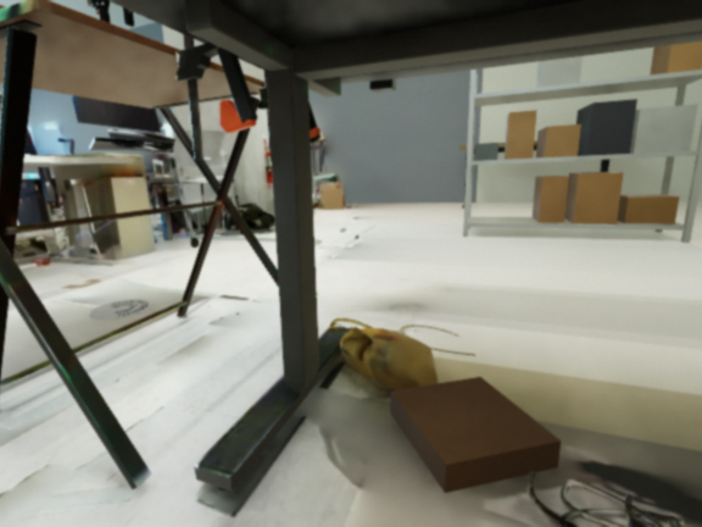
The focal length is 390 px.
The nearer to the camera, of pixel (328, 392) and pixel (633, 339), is pixel (328, 392).
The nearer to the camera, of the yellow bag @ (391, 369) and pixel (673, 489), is pixel (673, 489).
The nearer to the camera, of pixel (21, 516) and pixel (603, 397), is pixel (21, 516).
